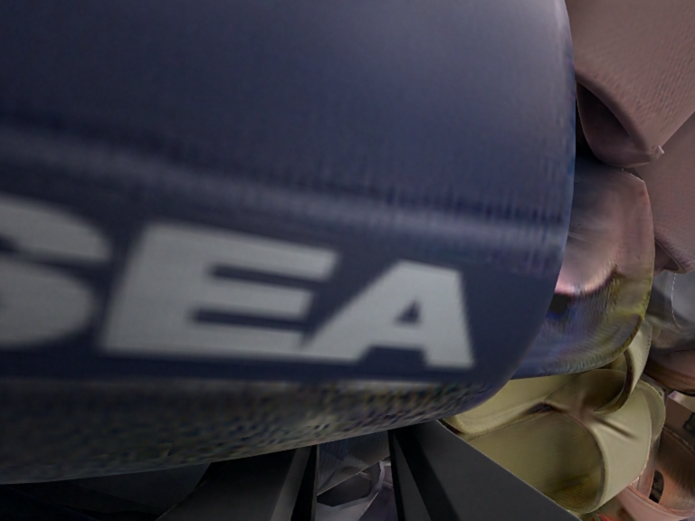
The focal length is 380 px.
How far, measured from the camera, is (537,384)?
0.327 meters

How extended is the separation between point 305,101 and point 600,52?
9.8cm

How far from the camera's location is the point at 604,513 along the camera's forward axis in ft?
1.418

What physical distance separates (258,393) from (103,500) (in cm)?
16.8

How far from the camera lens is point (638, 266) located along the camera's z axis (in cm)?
14.9

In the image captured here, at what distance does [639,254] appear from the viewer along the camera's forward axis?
150 millimetres

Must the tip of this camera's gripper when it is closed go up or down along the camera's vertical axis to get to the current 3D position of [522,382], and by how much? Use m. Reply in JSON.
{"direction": "down", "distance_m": 0.060}

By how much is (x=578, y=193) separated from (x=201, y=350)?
160 mm

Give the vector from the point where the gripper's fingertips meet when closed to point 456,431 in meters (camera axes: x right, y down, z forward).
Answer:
(0.089, 0.101, 0.203)

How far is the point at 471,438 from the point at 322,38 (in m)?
0.333

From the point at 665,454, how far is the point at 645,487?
57 mm

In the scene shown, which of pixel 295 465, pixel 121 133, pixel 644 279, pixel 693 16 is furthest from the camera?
pixel 644 279

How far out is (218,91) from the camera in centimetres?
3.7

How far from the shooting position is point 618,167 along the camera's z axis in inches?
5.92

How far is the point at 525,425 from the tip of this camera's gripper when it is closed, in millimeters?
285

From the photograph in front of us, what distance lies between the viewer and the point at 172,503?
0.187 m

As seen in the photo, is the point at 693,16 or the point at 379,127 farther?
the point at 693,16

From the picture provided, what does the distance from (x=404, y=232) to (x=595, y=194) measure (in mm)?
142

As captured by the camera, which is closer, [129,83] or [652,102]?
[129,83]

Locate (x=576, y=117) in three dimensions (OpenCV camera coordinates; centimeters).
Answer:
(9.4, -5.9, 15.7)

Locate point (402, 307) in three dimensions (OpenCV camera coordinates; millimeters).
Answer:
(7, 6, 47)

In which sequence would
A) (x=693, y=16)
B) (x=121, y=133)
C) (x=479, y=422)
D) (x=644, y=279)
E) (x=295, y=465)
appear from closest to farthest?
(x=121, y=133), (x=295, y=465), (x=693, y=16), (x=644, y=279), (x=479, y=422)

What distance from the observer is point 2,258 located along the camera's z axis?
31mm

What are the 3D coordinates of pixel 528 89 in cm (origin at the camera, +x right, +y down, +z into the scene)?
(2.5, -2.4, 5.3)

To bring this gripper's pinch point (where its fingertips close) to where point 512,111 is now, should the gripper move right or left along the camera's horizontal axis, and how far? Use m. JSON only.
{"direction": "right", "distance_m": 0.021}

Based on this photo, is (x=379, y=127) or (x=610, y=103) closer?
(x=379, y=127)

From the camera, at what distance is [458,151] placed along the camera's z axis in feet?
0.157
